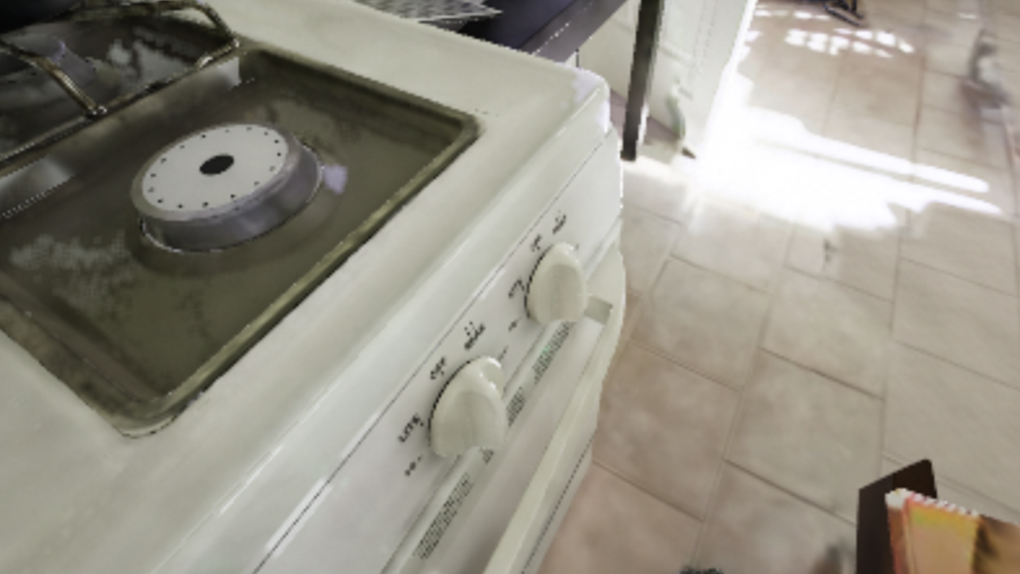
> Set the gripper width for the stove knob at pixel [554, 302]: how wide is it?
35 mm
> What is the distance between the grate at pixel [50, 66] and the stove knob at pixel [554, 302], measured point to point?
331 mm
> How far does the camera sit from the stove knob at pixel [554, 302]?
289 mm
